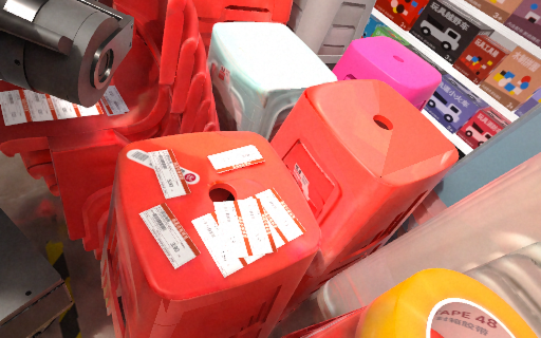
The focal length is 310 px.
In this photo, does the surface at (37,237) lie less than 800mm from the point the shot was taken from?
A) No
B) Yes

A

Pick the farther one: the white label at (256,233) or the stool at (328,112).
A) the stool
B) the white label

A

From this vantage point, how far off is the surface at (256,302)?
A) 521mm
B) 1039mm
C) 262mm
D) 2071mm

A

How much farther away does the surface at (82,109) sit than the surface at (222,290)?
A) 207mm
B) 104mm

A

